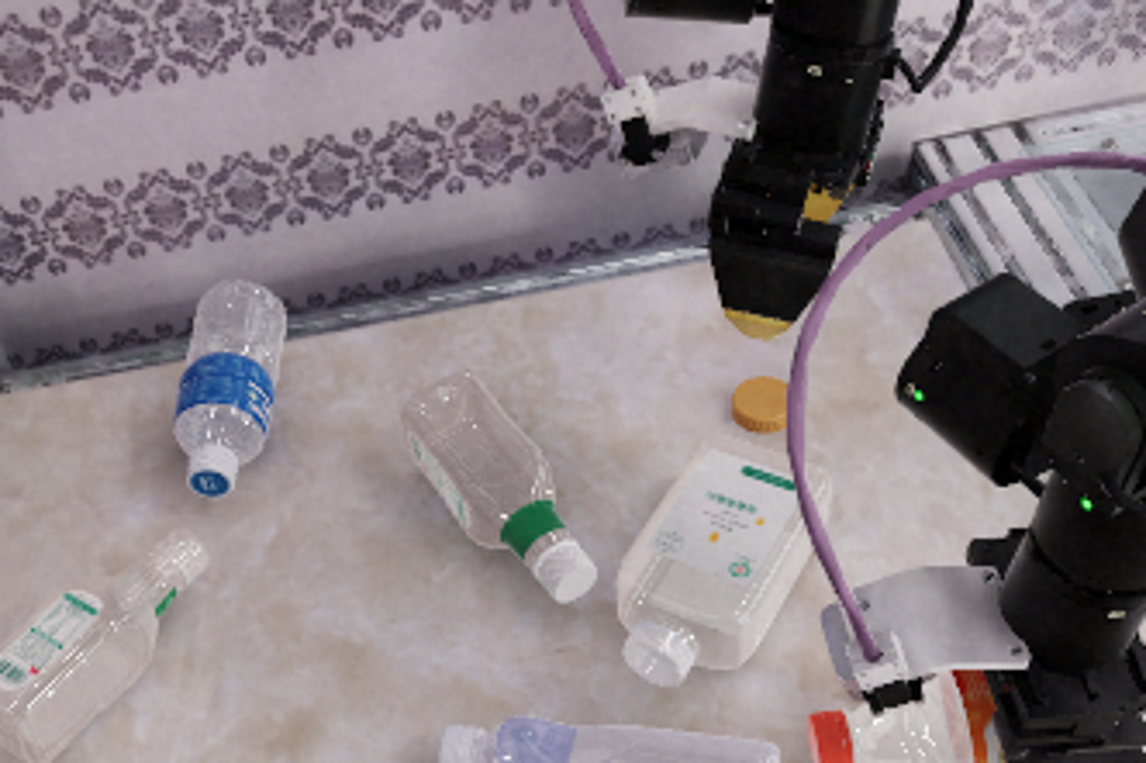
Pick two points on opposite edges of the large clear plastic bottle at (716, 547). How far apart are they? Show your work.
True size ≈ 8.8 cm
Opposite edges: (653, 511), (790, 590)
Apparent size = sqrt((790 - 653)^2 + (590 - 511)^2) = 158 px
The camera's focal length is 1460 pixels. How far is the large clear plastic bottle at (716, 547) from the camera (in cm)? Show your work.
Depth = focal length * true size / apparent size = 1460 * 8.8 / 158 = 81.3 cm
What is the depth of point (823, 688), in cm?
80.4
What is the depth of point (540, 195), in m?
1.084
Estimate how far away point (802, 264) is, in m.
0.701
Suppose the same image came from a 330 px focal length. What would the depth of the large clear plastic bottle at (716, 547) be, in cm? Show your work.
Depth = focal length * true size / apparent size = 330 * 8.8 / 158 = 18.4 cm
